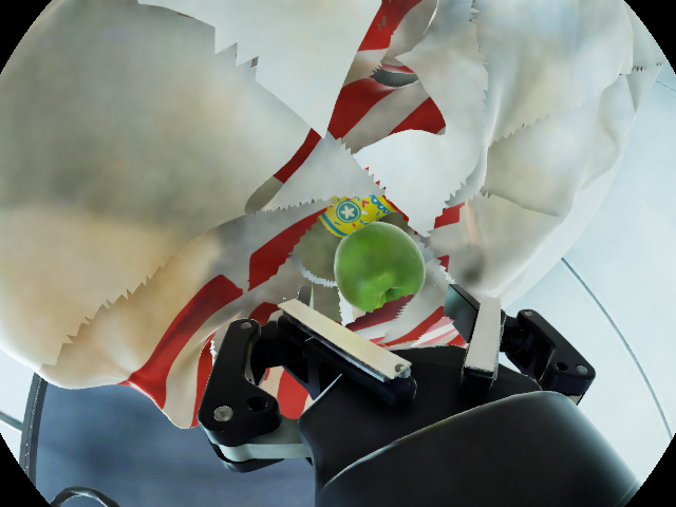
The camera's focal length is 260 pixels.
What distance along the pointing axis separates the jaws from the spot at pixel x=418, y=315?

86 mm

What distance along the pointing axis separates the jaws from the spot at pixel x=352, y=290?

27 mm

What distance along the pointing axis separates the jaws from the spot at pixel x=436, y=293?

89 mm

